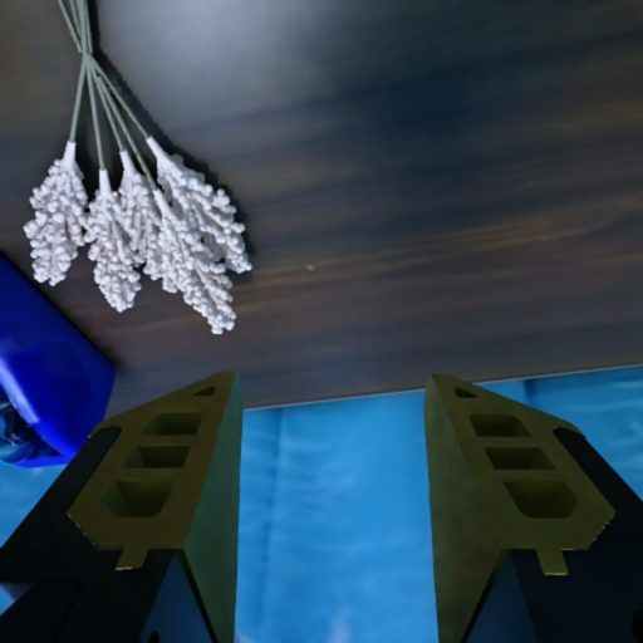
Input: Please report the distance between the lens and point (113, 271).
Output: 279 millimeters
Input: Is distance camera to point (122, 628) smaller than 120 millimeters? Yes or no?
Output: yes
Input: Point (598, 583) vs point (43, 338): is the first one farther from the camera? Yes or no?
Output: no
Input: In the actual world, point (626, 530) is how far from point (122, 628)?
Output: 71 millimeters
